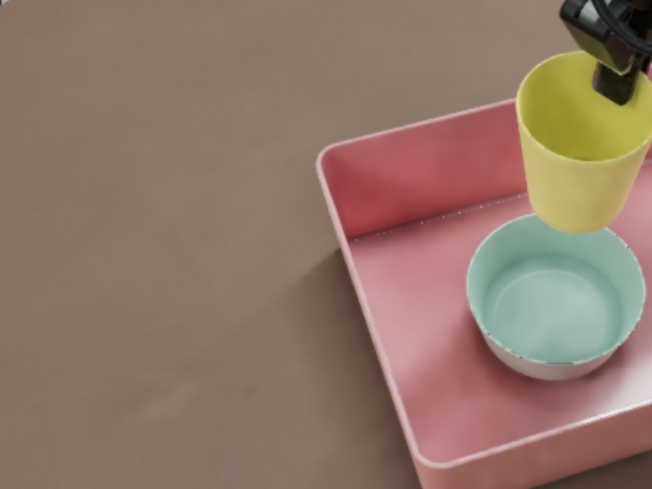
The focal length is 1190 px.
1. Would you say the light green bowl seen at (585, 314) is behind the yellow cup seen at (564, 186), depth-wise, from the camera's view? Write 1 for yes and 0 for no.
1
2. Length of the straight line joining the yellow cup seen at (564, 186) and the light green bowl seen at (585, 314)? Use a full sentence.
The Euclidean distance from the yellow cup seen at (564, 186) to the light green bowl seen at (585, 314) measures 21.4 cm.
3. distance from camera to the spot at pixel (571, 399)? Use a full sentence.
The z-distance from the camera to the spot at pixel (571, 399) is 78.3 cm.
